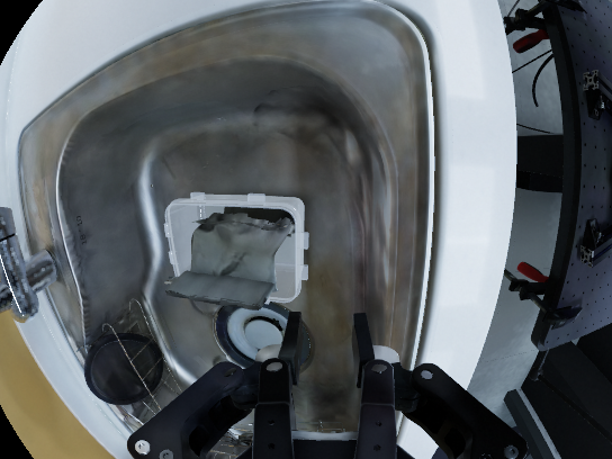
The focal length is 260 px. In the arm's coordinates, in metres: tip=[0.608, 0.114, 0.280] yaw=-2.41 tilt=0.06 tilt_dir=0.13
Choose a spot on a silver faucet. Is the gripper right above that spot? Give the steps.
Silver faucet: pixel (44, 266)
Spot straight below the gripper: (338, 227)
Gap right in the image ≈ -0.354 m
Gap up in the image ≈ 0.005 m (as if seen from straight overhead; perspective puts the point's pixel below the landing spot)
Image right, in the arm's axes = (cos(yaw), sin(yaw)) = (cos(-2.41), sin(-2.41)) = (-0.744, -0.668)
Image up, in the arm's axes = (-sin(yaw), cos(yaw)) = (0.668, -0.744)
Move = gap right · image right + gap up · image up = -0.354 · (-0.744, -0.668) + 0.005 · (0.668, -0.744) = (0.267, 0.233) m
Goal = tip + move = (0.608, 0.114) + (0.267, 0.233) = (0.875, 0.347) m
Distance to move = √(0.267² + 0.233²) = 0.354 m
Lined up (within 0.02 m)? 0.354 ≥ 0.02, so no
